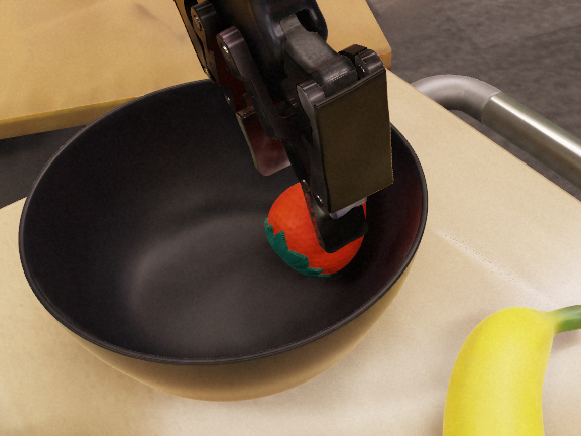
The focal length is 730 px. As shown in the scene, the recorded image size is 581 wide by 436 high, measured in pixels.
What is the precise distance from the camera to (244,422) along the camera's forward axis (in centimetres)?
30.8

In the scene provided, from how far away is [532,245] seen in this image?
0.363 meters

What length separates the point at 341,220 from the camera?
0.300m

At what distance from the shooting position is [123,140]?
364 mm

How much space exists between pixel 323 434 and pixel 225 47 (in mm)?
159

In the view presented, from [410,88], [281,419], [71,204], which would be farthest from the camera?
[410,88]

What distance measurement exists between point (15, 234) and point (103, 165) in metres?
0.075

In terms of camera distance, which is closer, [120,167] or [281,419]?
[281,419]

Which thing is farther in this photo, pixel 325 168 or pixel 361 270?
pixel 361 270

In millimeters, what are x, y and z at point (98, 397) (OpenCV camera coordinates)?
(-84, 78, 322)

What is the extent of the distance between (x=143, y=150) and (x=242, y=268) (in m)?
0.079

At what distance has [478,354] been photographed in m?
0.280

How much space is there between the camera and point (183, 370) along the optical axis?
0.256m

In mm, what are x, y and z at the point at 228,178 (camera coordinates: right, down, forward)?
(-33, -21, 391)

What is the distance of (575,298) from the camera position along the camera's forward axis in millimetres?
339

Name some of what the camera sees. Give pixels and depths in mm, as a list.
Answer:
- yellow banana [496,377]: 270 mm

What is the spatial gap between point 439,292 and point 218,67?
0.484ft

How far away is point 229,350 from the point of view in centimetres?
33.0
